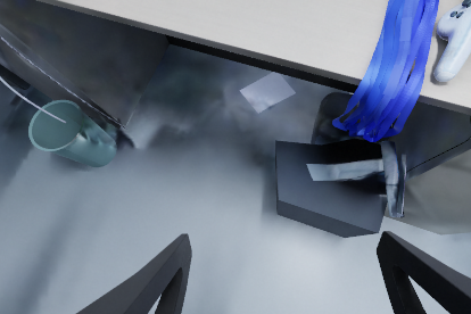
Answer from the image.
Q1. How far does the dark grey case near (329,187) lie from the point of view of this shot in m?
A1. 0.753

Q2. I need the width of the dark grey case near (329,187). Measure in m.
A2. 0.348

